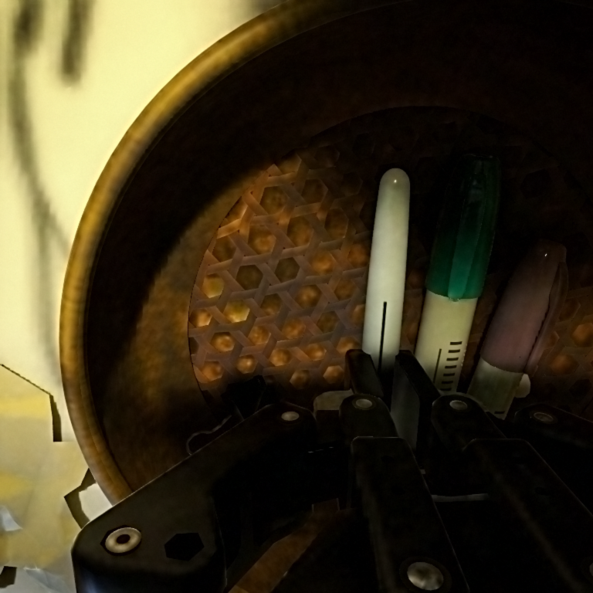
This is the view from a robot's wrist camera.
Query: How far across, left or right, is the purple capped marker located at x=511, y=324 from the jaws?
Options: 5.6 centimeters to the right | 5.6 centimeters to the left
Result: 5.6 centimeters to the right
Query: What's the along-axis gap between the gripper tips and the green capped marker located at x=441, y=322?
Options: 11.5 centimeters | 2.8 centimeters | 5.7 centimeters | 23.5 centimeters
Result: 2.8 centimeters
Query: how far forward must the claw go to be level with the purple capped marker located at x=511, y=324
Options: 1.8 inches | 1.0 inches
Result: 1.0 inches
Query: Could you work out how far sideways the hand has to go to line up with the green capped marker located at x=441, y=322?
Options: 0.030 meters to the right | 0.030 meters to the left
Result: 0.030 meters to the right
